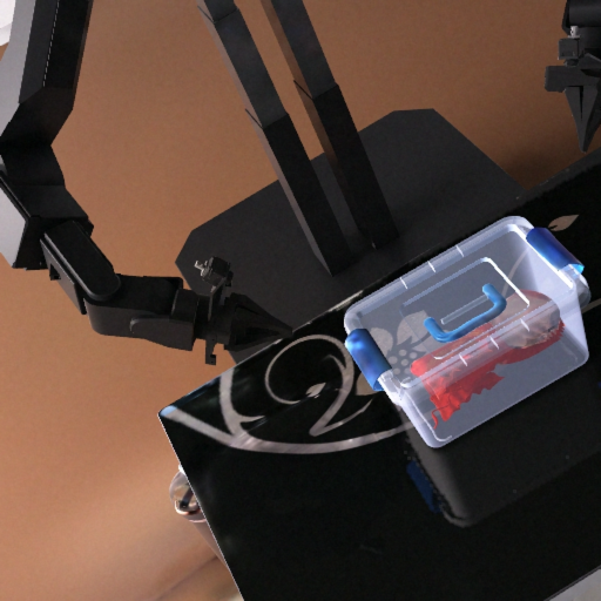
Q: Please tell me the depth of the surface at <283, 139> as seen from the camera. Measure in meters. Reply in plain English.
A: The camera is 1.89 m from the surface at <283, 139>.
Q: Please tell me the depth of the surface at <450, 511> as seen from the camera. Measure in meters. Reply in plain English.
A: The camera is 1.44 m from the surface at <450, 511>.
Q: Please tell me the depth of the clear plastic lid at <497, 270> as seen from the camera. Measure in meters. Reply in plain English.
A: The camera is 1.51 m from the clear plastic lid at <497, 270>.
